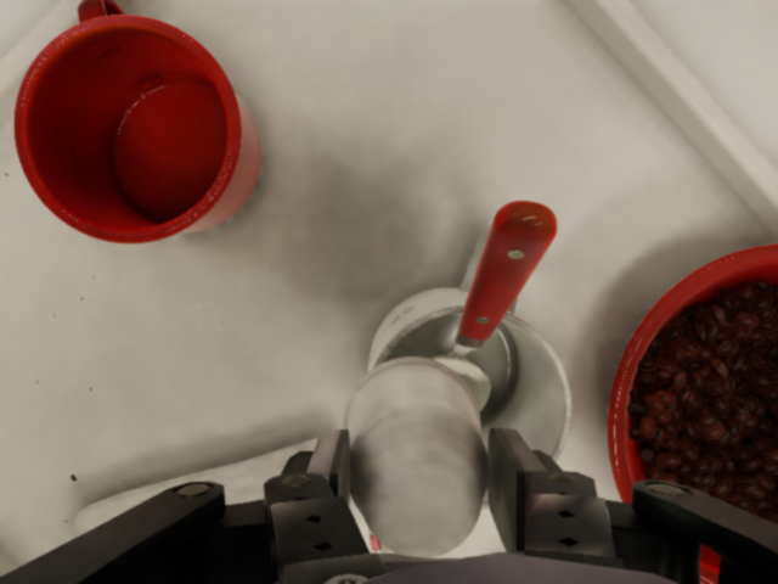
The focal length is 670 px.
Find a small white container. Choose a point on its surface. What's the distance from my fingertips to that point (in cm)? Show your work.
Where the fingertips would meet: pixel (418, 462), depth ≈ 17.6 cm
Small white container: pixel (401, 499), depth ≈ 15.2 cm
Ahead = object depth - fingertip depth = 15.2 - 17.6 = -2.4 cm
Right of the fingertips ≈ -0.5 cm
Down from the fingertips ≈ 0.2 cm
Total distance = √(ahead² + right² + down²) = √((-2.4)² + (-0.5)² + 0.2²) = 2.5 cm
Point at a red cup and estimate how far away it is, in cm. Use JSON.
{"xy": [114, 135], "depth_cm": 34.6}
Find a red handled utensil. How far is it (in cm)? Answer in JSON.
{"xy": [494, 282], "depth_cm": 21.9}
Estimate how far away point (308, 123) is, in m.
0.349
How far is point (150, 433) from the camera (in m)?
0.363
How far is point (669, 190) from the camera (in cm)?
35.3
